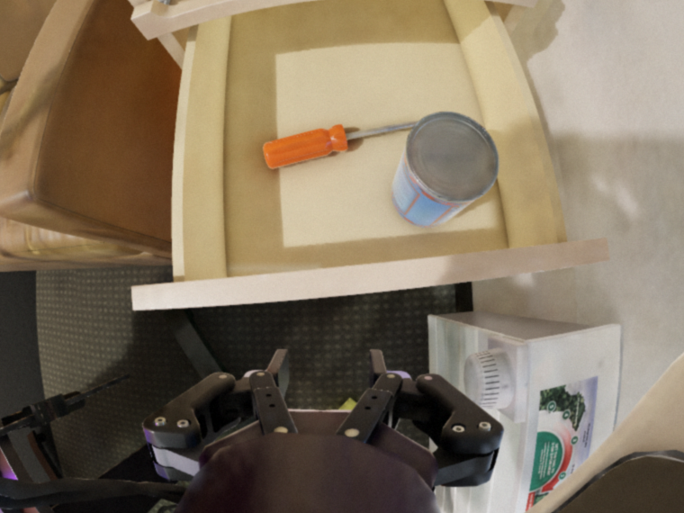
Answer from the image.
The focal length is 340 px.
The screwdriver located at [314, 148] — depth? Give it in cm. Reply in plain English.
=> Roughly 32.8 centimetres from the viewpoint.
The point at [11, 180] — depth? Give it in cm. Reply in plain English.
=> Roughly 21.0 centimetres from the viewpoint.
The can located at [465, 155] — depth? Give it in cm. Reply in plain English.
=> Roughly 23.8 centimetres from the viewpoint.
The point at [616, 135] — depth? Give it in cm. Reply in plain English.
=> Roughly 25.7 centimetres from the viewpoint.
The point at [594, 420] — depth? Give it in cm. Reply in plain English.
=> Roughly 25.5 centimetres from the viewpoint.
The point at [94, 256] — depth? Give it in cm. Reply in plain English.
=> Roughly 55.6 centimetres from the viewpoint.
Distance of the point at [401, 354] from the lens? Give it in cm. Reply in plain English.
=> Estimated at 86.7 centimetres.
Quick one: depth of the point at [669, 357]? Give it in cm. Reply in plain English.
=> About 19.4 centimetres.
